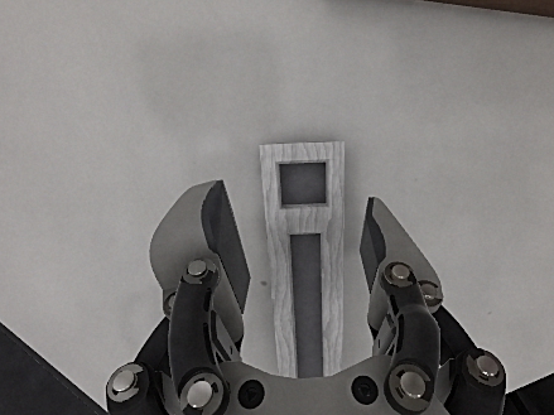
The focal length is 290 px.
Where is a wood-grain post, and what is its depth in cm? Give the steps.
Pixel: (313, 251)
Edge pixels: (268, 261), (342, 258)
Size in the image = √((342 - 268)² + (261 - 258)²) = 74 px
Real size ≈ 4.2 cm
Distance = focal length · real size / size in the image = 290 · 4.2 / 74 = 16.5 cm
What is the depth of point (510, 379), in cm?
21.7
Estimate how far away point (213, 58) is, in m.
0.147
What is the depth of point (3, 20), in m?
0.141
